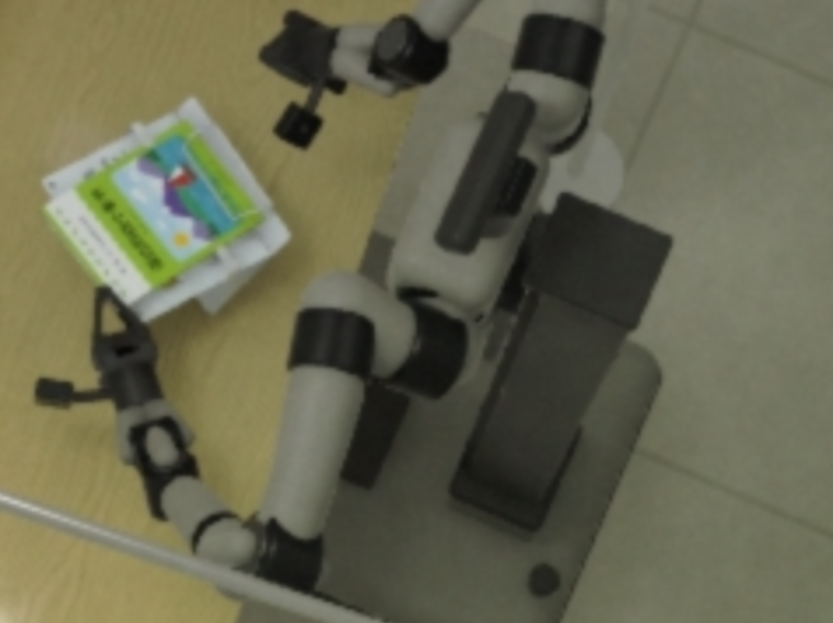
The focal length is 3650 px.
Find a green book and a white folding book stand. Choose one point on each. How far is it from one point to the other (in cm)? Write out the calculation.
Green book: pixel (145, 211), depth ≈ 413.5 cm
White folding book stand: pixel (236, 260), depth ≈ 415.7 cm
Difference in the image plane ≈ 11.7 cm
Depth difference = 415.7 - 413.5 = 2.2 cm
Distance = √(difference in the image plane² + depth difference²) = √(11.7² + 2.2²) = 11.9 cm
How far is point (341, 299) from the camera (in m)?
3.714
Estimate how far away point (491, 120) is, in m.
3.681
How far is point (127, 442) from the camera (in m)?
3.997
